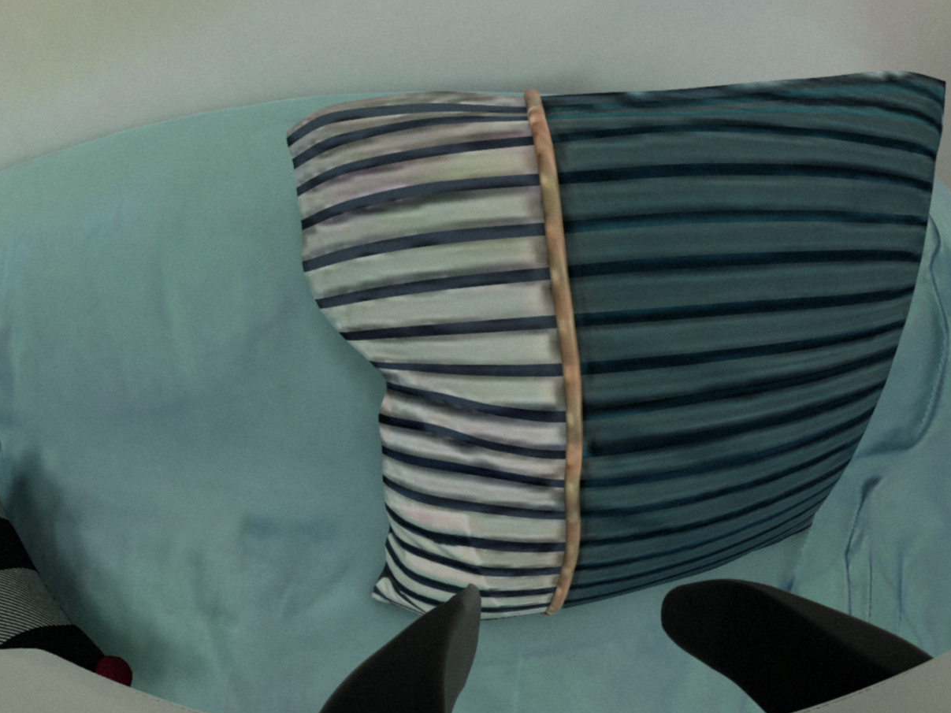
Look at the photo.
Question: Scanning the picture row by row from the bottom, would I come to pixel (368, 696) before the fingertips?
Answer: yes

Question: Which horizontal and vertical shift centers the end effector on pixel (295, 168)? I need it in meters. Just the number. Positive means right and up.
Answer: (-0.151, 0.218)

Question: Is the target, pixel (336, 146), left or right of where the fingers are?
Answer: left

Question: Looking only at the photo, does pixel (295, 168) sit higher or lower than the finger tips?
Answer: higher

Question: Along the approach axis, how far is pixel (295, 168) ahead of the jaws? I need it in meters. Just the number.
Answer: 0.153

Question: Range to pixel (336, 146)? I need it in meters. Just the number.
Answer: 0.295

